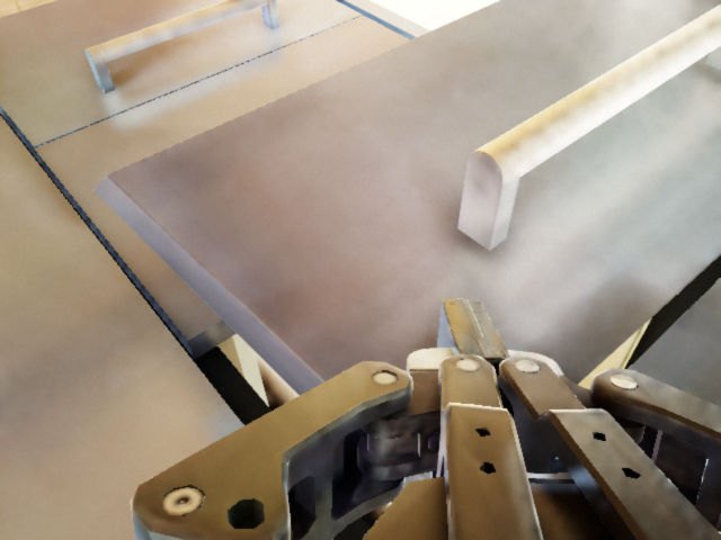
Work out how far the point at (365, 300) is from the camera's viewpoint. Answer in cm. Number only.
19.0
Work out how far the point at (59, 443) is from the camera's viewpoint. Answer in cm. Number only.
27.3
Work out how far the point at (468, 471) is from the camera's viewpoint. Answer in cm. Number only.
8.8
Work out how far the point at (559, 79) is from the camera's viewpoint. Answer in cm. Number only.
27.1
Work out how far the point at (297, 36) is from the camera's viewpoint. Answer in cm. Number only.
53.6
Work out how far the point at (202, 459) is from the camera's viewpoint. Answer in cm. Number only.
9.4
